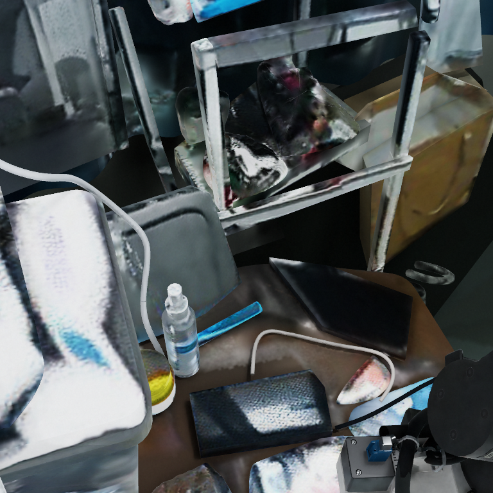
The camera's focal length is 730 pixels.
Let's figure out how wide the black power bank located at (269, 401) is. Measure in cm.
6.4 cm.

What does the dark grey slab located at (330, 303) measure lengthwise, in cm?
13.5 cm.

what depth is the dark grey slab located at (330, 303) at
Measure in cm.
74.6 cm.

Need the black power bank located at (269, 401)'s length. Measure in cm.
12.2 cm.

